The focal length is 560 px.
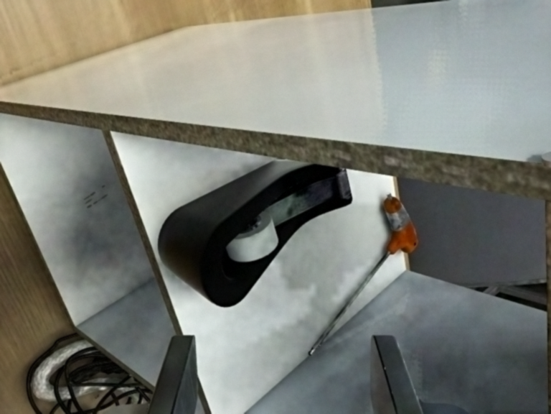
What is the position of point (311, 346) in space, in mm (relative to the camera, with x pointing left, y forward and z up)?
(-37, 566, -140)

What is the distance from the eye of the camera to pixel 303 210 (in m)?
0.451

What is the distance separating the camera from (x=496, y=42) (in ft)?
1.031

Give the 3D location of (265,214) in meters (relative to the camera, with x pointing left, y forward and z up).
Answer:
(0.008, 0.421, -0.006)

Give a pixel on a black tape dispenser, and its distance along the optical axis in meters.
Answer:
[212,227], 0.375 meters

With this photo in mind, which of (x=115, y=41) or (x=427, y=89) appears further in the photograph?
(x=115, y=41)

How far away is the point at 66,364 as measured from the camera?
0.696 m

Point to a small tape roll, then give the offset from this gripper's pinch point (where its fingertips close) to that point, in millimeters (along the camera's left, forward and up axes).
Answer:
(261,244), offset (13, 233, 19)

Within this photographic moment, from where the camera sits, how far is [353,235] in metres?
0.582

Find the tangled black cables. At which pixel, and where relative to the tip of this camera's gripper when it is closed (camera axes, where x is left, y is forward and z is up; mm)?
[95,384], offset (236, 557, -185)

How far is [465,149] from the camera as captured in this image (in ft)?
0.627

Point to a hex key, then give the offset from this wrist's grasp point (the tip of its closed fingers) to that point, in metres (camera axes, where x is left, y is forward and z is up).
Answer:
(397, 217), offset (-0.129, 0.433, 0.035)

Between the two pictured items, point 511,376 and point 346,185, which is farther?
point 511,376

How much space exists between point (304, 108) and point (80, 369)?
1.864 ft

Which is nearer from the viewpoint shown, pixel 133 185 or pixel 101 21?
pixel 133 185

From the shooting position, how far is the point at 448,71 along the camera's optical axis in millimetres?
282

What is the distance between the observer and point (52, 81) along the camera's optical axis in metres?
0.560

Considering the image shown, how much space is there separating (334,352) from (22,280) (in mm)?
383

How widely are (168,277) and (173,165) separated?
0.282 ft

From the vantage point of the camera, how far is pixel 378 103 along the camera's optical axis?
260mm

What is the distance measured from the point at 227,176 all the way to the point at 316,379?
219 millimetres
